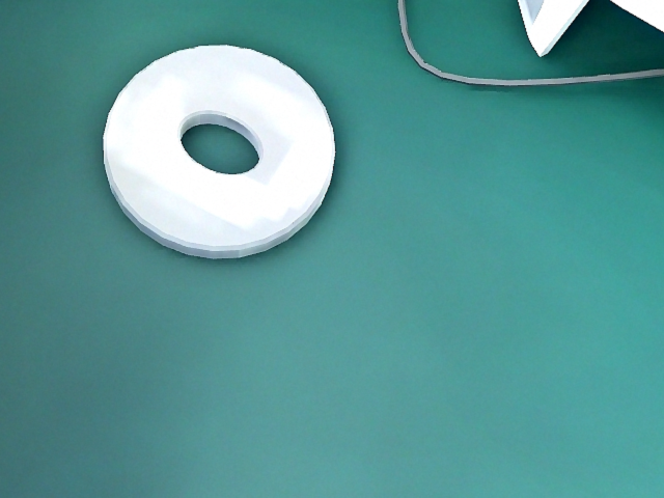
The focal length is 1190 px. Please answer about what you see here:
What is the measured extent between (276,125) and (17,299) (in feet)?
0.187

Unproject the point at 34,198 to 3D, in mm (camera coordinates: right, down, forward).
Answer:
(-54, -9, 218)

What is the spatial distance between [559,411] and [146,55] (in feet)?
0.339

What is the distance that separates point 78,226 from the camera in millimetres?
217

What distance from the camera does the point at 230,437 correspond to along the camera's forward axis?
0.205 m

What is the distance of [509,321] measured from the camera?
0.718 ft

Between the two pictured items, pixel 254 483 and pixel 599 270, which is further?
pixel 599 270

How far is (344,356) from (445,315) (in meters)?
0.020

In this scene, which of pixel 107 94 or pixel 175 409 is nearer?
pixel 175 409

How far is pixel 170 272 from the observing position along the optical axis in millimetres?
216

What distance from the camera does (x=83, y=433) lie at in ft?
0.666

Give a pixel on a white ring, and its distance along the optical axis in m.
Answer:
(242, 221), 0.216 m

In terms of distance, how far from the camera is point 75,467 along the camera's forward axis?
20.1 cm

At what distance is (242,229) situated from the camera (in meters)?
0.215

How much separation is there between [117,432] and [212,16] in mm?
85

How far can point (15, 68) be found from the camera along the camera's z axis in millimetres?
228

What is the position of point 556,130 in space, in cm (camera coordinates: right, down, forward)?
(4.4, -2.3, 23.5)
